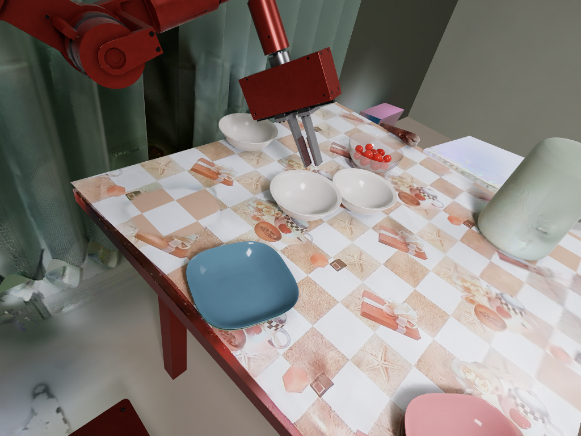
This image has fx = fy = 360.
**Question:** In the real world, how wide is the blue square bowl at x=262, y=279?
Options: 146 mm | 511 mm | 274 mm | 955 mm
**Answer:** 146 mm

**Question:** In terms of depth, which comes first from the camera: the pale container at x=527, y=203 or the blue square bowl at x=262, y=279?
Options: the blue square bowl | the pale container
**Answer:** the blue square bowl

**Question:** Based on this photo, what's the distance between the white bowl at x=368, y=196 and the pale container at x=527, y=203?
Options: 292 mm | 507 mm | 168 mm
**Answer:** 292 mm

